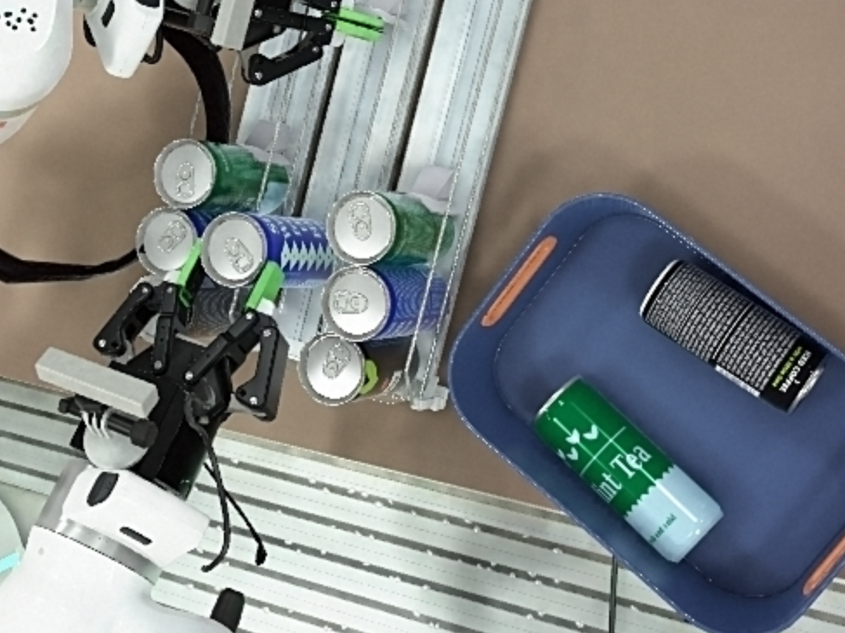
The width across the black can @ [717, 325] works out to 0.052 meters.
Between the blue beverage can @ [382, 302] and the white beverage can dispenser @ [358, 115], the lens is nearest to the blue beverage can.
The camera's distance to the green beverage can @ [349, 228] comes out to 1.004 meters.
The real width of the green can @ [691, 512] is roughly 0.053 meters.
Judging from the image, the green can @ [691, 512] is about 0.133 meters long.
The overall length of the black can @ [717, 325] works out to 0.120 meters.
